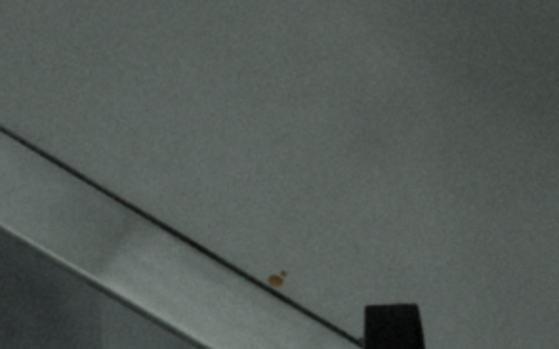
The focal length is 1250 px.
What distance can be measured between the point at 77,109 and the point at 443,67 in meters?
0.066

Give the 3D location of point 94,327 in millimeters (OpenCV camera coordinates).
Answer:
(-50, 42, 344)

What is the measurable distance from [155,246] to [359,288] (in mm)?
39

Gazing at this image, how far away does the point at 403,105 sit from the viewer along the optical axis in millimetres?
225

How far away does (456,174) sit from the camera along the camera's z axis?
0.228m

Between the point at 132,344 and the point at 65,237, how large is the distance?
0.404 ft

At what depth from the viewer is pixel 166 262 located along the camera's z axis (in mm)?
234

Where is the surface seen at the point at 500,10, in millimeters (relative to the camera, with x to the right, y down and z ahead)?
(39, -29, 219)

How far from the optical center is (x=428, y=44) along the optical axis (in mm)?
221

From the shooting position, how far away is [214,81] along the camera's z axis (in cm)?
22.4

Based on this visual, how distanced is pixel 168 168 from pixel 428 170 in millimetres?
47

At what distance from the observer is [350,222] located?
0.232 metres

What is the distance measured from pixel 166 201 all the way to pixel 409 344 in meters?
0.088

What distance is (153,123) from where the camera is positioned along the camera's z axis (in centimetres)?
22.7

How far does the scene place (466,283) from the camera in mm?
235

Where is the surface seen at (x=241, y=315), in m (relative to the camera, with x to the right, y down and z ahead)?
(-0.007, 0.027, 0.237)

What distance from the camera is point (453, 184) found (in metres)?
0.229
